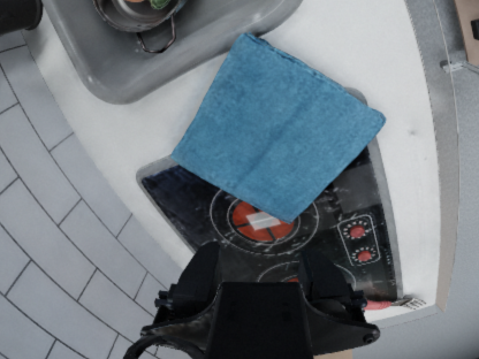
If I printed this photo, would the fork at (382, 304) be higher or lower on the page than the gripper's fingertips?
lower
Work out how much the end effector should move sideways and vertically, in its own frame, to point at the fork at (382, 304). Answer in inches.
5.5 in to the right and 5.1 in down
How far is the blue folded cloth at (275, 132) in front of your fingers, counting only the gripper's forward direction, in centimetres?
around 3.4 cm
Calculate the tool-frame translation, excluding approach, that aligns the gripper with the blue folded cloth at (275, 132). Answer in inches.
0.4 in to the right and 2.8 in up
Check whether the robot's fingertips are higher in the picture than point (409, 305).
yes
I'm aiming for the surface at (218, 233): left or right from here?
left
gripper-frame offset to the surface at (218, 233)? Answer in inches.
1.5 in to the left, 1.1 in down and 3.0 in forward
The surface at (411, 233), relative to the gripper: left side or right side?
right
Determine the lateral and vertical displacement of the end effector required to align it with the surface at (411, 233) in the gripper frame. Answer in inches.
5.5 in to the right and 0.9 in down
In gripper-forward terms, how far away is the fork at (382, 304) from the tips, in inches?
around 2.8 in
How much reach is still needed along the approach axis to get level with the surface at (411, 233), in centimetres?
around 5.7 cm
